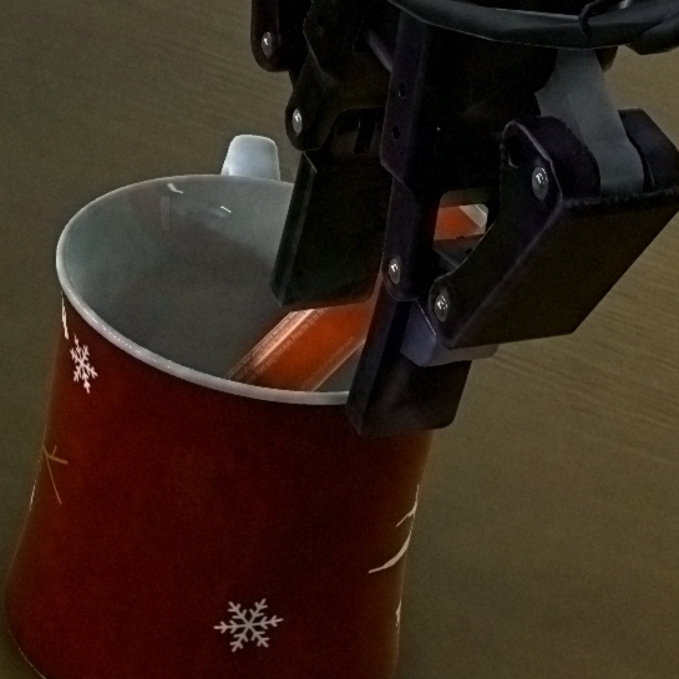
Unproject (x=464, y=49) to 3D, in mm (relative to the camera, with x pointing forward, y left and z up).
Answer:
(632, -23, 53)

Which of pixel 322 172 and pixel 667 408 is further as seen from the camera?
pixel 667 408

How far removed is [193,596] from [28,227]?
224 mm

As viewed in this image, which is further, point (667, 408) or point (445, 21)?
point (667, 408)

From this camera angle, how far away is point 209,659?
743 mm

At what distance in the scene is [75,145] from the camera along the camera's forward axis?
0.981 meters

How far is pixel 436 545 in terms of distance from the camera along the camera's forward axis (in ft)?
2.754

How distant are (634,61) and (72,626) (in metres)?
0.409

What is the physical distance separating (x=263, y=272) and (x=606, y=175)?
0.193 metres

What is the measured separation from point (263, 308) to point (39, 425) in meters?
0.087

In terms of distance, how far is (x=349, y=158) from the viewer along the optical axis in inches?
27.50

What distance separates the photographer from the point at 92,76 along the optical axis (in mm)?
1019

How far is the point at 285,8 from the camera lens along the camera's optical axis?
696 millimetres

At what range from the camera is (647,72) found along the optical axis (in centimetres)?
109.4

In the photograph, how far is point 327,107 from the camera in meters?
0.683

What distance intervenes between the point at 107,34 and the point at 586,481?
0.250 meters

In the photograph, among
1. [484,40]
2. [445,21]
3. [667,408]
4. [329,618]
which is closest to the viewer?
[445,21]

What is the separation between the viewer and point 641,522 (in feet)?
2.839

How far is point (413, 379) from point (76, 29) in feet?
1.263

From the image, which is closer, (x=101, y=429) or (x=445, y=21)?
(x=445, y=21)

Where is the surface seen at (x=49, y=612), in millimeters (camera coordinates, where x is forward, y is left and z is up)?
(757, 64, -60)

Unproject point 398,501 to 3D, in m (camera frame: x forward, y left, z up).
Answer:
(0.745, -0.013, -0.035)

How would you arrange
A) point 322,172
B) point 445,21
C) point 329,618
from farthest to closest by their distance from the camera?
point 329,618, point 322,172, point 445,21
